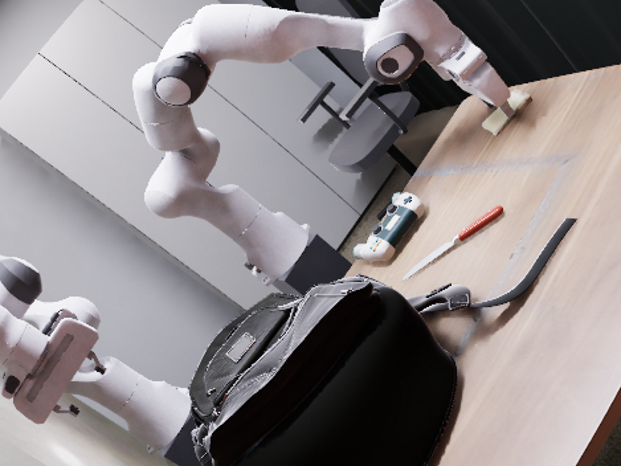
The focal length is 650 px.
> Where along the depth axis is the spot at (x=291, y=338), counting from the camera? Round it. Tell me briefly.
About 0.90 m.
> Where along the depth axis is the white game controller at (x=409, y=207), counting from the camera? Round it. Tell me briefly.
About 1.20 m.
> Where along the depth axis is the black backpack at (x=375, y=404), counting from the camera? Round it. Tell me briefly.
About 0.77 m.
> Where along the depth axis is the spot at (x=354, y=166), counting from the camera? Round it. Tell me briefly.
About 2.88 m.
